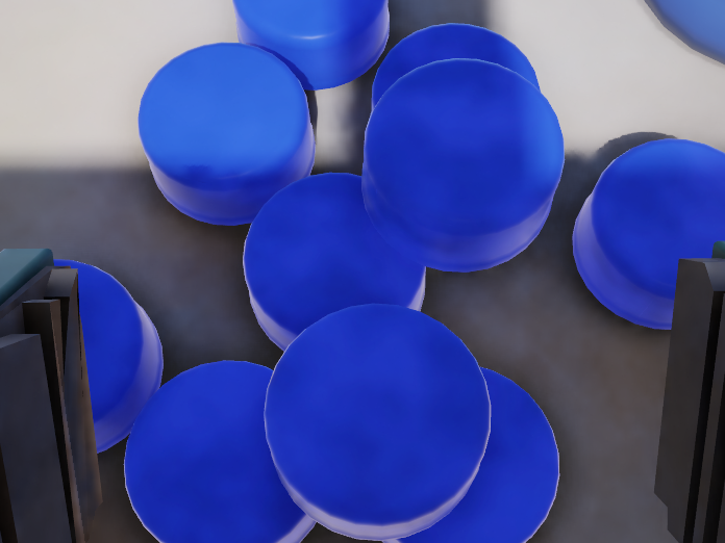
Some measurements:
(1) I'd like the distance from the camera to the blue bottle cap at (398, 428). Measure in metres. Just the number.
Solution: 0.107
(2) Is it the case that the point at (56, 304) lies farther from the camera than the point at (182, 186)?
Solution: No.
(3) Range to the point at (53, 466) (metres)? Just the number.
Solution: 0.064
(4) Depth reading at the point at (216, 387) (metres)? Just the number.
Solution: 0.126
(5) What's the distance from my viewpoint to the point at (374, 96) (metres)? Just the number.
Solution: 0.146
(6) How far does the point at (291, 3) lie from the point of view of this shot (metres)? Just the number.
Solution: 0.155
